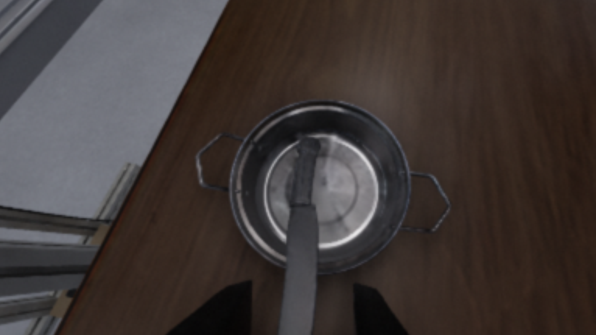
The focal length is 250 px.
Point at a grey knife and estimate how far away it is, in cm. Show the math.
Location: (296, 268)
Opposite edges: (286, 249), (318, 252)
Apparent size = √((318 − 286)² + (252 − 249)²) = 32 px
Physical size ≈ 1.6 cm
Distance = focal length × physical size ÷ apparent size = 250 × 1.6 ÷ 32 = 12.5 cm
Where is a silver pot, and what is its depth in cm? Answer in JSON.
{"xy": [352, 181], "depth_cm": 16.7}
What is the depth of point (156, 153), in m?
0.177
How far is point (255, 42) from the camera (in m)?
0.221
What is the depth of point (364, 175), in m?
0.169
